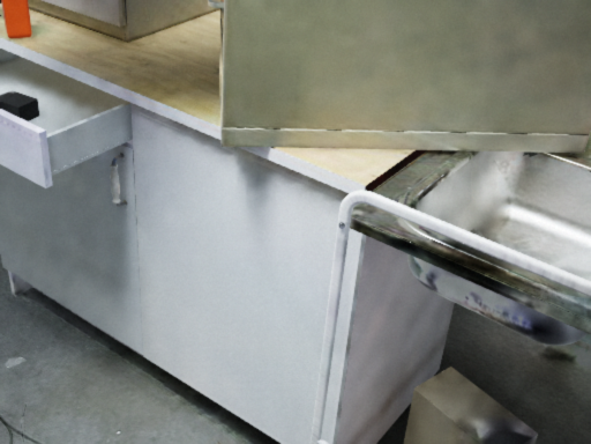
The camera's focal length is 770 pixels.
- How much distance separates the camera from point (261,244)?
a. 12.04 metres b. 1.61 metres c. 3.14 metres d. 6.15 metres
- b. 1.61 metres
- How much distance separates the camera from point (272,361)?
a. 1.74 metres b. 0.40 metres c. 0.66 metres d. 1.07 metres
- a. 1.74 metres
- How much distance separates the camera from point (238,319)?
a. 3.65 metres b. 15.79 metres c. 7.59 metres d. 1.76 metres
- d. 1.76 metres
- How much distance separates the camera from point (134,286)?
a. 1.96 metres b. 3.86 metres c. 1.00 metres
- a. 1.96 metres
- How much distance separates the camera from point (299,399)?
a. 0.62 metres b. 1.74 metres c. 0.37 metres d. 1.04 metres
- b. 1.74 metres
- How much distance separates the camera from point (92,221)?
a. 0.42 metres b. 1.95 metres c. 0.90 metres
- b. 1.95 metres
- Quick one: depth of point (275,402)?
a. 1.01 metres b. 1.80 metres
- b. 1.80 metres
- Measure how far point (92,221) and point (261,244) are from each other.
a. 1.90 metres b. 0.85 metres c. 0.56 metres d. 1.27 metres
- c. 0.56 metres
